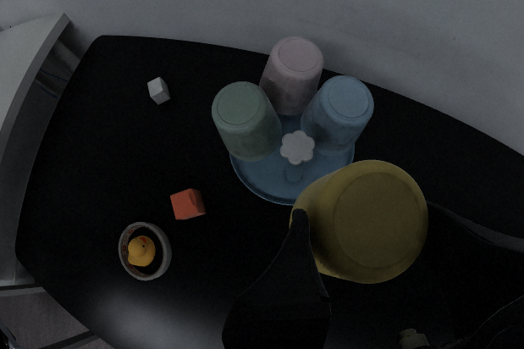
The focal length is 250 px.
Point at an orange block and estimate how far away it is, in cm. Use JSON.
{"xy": [191, 207], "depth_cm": 31.8}
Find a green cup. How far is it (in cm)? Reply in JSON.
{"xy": [250, 136], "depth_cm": 24.0}
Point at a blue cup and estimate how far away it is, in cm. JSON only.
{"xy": [348, 117], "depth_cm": 22.1}
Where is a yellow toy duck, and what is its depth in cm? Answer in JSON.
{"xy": [138, 257], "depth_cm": 31.6}
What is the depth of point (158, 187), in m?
0.362
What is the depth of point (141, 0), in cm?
32.9
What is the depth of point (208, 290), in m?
0.323
